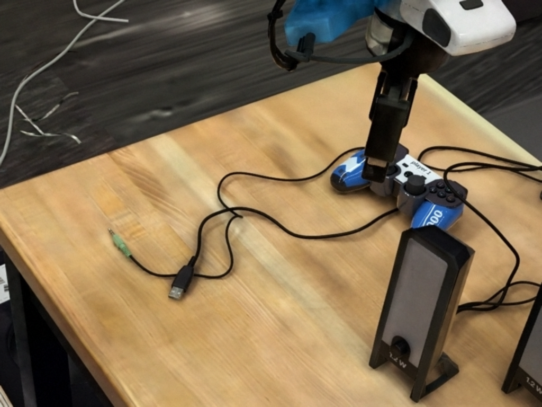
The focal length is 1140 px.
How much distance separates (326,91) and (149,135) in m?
1.562

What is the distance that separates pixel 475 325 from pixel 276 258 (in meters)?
0.221

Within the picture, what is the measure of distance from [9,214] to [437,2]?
1.864 ft

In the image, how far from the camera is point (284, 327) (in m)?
1.137

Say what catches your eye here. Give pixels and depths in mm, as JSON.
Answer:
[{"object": "black cable", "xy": [310, 237], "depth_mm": 1237}, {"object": "usb plug", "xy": [177, 290], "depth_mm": 1160}]

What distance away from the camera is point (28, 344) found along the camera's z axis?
1.361 meters

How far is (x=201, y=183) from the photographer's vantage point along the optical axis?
1302 millimetres

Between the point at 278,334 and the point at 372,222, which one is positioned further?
the point at 372,222

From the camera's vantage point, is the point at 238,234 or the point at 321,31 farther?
the point at 238,234

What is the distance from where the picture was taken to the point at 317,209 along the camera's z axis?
4.195ft

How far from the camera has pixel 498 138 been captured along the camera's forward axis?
4.589 feet

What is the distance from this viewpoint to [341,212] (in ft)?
4.186

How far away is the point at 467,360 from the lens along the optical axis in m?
1.115

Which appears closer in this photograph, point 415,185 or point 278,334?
point 278,334

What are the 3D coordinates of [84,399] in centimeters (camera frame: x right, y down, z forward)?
(-26.6, 28.0, 162.5)

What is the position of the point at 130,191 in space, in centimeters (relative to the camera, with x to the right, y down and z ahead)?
(-15.9, -1.3, 128.5)

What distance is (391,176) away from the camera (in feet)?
4.141

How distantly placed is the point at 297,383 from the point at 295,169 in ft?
1.069
